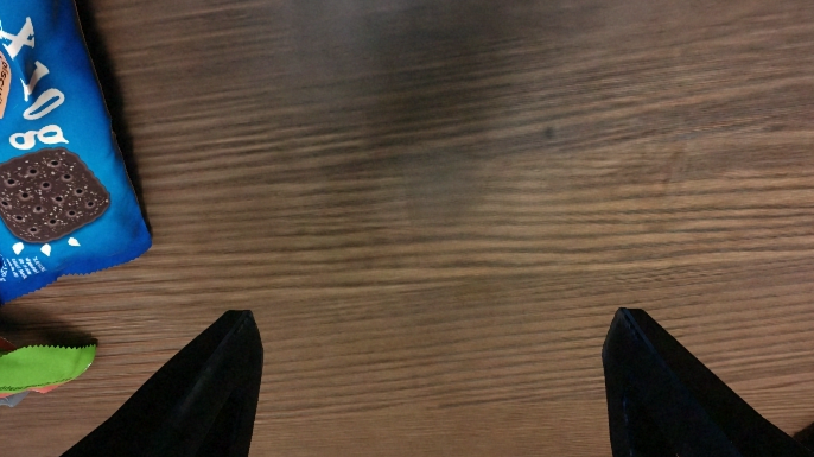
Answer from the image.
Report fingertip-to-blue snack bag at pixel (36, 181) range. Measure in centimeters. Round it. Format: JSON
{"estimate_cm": 17}
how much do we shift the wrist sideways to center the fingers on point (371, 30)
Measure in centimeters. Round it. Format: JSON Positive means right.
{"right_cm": -2}
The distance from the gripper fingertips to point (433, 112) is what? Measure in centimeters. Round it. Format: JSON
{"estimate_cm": 12}
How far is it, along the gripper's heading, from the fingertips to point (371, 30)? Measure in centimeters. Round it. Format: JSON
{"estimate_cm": 12}
